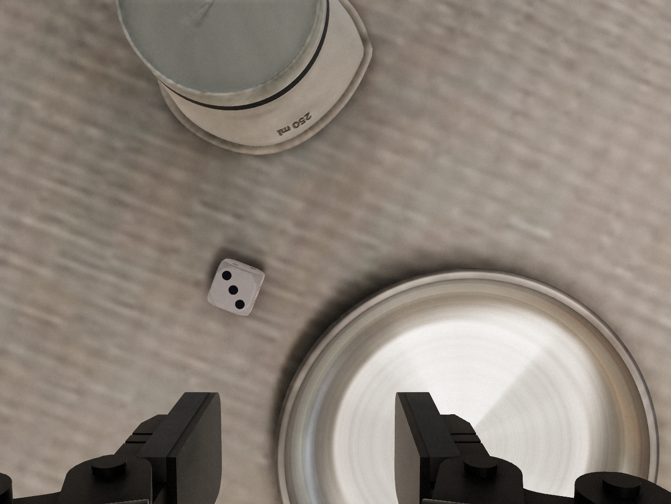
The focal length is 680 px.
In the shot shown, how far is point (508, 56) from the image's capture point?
247 mm

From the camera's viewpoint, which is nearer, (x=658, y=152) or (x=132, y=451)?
(x=132, y=451)

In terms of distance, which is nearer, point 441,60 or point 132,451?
point 132,451

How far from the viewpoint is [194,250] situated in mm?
253

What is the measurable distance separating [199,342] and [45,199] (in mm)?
78

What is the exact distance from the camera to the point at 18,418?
0.851 ft

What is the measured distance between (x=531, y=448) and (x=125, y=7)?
0.680 ft

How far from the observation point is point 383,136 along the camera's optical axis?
250 millimetres

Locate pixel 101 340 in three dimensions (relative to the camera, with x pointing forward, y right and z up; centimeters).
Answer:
(25.7, -8.9, -3.3)

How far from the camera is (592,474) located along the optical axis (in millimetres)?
98

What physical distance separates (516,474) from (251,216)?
17.1 cm

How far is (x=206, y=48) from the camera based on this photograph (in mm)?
167

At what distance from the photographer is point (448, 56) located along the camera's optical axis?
24.7 cm

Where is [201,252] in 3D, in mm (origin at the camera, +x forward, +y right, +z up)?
(253, -50, 0)

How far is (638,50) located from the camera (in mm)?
247

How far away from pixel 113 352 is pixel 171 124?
88 millimetres
